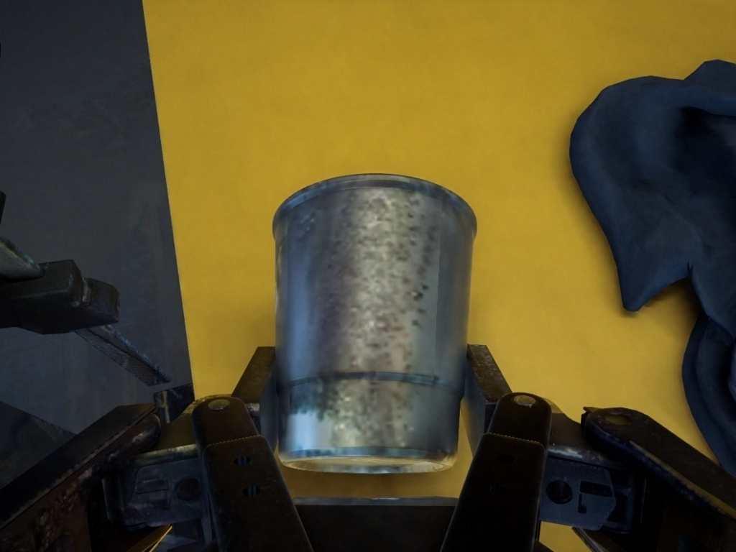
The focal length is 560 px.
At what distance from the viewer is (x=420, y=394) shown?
0.449 feet

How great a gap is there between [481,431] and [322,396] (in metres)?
0.039

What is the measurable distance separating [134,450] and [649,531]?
0.106 metres

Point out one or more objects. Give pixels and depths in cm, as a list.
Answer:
- metal cup [376,383]: 13.5 cm

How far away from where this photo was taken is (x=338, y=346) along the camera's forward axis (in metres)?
0.138

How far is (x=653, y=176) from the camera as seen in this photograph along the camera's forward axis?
231 millimetres

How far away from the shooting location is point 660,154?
0.763 ft

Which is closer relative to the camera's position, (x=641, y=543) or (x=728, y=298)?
(x=641, y=543)

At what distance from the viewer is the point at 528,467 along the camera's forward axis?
0.305 ft

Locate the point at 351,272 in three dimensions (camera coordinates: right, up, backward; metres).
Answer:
(-0.004, 0.001, -0.143)

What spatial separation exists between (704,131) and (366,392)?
0.194 m

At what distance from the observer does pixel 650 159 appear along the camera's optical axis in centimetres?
23.2

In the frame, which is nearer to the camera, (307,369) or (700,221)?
(307,369)

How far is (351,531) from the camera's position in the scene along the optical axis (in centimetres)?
8.8

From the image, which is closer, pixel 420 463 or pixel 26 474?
pixel 26 474

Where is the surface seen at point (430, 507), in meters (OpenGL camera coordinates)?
(0.010, -0.039, -0.094)

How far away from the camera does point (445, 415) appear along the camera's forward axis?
0.141 meters

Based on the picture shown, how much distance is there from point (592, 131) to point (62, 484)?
0.226 m
